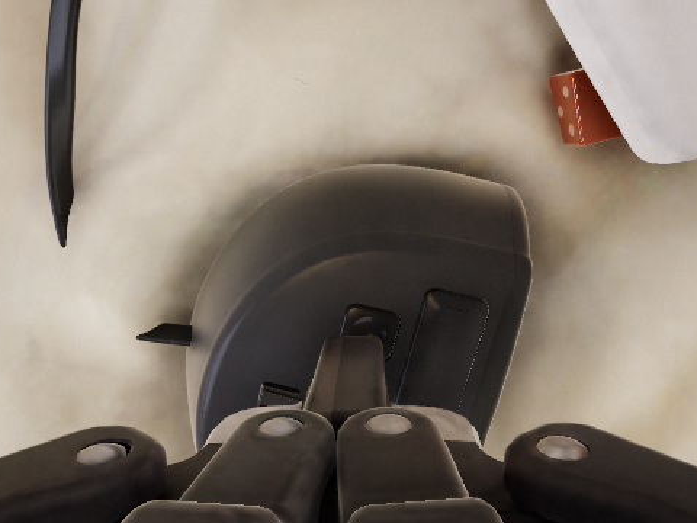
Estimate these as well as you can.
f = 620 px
1. For this image, determine the depth of the surface at <623, 413>.
(1) 23.4 cm
(2) 15.6 cm
2
2. How far does the surface at <301, 456> lie from the point of view of this shot?
(1) 13.5 cm
(2) 6.5 cm
2
3. Compute the norm of the vector from the surface at <388, 169> to the surface at <623, 413>.
(1) 8.7 cm
(2) 18.7 cm
(3) 40.2 cm
1
4. How far is the surface at <241, 252> from me, looking through this camera?
(1) 31.6 cm
(2) 8.7 cm
(3) 20.5 cm
(4) 13.3 cm
4
5. what's the real distance the surface at <241, 252> to the surface at <301, 167>
(1) 0.5 cm
(2) 0.2 cm
(3) 2.5 cm
(4) 1.1 cm
3
6. Please give distance of the surface at <301, 456> from the surface at <243, 406>.
(1) 6.6 cm
(2) 9.7 cm
1
7. Which is the more distant of the surface at <115, 439> and the surface at <388, 169>?
(1) the surface at <115, 439>
(2) the surface at <388, 169>
2
